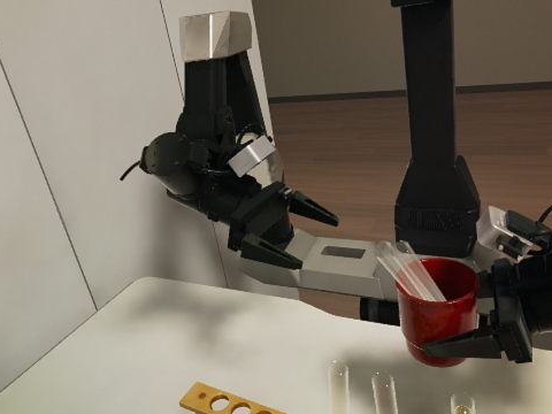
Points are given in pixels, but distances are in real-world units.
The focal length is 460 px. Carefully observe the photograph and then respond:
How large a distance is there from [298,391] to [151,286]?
42.5cm

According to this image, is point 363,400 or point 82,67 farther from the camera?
point 82,67

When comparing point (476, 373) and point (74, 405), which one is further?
point (74, 405)

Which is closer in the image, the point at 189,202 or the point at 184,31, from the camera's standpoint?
the point at 189,202

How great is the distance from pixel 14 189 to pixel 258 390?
0.483 metres

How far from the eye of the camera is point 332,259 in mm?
953

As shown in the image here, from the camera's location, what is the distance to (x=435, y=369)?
629 mm

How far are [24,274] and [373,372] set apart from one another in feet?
1.848

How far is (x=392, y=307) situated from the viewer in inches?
34.81

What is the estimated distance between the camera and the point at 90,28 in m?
0.837

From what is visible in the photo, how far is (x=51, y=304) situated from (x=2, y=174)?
0.772ft

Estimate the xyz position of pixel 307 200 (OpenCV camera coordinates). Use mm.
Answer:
(41, -8, 603)

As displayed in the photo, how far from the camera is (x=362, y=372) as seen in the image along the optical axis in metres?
0.646

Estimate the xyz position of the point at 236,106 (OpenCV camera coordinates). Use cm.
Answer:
(-6.7, -17.1, 78.7)

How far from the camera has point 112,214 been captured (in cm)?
90.7

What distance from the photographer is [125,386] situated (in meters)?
0.692

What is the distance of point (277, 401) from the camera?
0.622 meters
